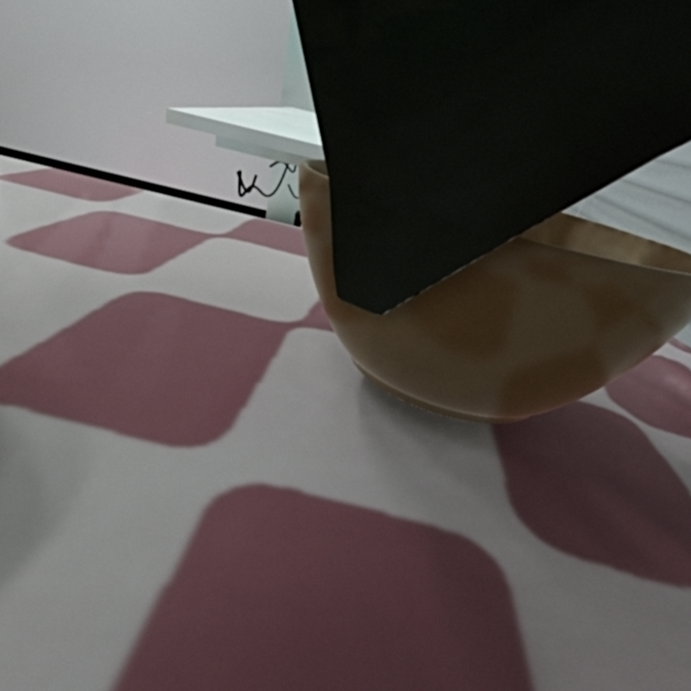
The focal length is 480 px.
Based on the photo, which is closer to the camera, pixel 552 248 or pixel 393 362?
pixel 552 248

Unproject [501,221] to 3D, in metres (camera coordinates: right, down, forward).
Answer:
(0.025, -0.019, 0.078)

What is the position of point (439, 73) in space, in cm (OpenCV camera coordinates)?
(1.2, -3.5, 6.7)

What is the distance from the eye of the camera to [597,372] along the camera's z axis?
115 millimetres

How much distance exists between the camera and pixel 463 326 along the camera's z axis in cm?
10.6

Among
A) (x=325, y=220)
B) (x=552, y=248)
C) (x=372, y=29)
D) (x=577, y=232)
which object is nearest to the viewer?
(x=372, y=29)

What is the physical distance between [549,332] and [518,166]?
0.043 meters

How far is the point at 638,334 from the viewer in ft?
0.349

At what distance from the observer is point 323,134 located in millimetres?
87

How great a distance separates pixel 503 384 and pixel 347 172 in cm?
6.1

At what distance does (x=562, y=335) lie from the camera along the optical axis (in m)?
0.103

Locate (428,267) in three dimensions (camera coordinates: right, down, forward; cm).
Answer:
(1.6, -1.4, 9.3)

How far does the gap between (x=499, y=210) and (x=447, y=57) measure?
2.3cm

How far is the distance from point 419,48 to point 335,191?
33 millimetres

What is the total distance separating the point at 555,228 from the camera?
19.1 centimetres

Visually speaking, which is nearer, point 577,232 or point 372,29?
point 372,29

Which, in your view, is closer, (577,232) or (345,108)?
(345,108)

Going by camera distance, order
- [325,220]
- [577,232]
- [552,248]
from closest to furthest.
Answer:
[552,248] < [325,220] < [577,232]

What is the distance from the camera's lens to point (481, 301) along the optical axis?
0.101 metres

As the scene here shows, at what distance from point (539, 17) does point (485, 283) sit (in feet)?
0.160

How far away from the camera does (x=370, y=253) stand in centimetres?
9.9

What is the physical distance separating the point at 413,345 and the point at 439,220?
3.7cm

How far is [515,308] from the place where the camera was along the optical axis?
0.100 meters
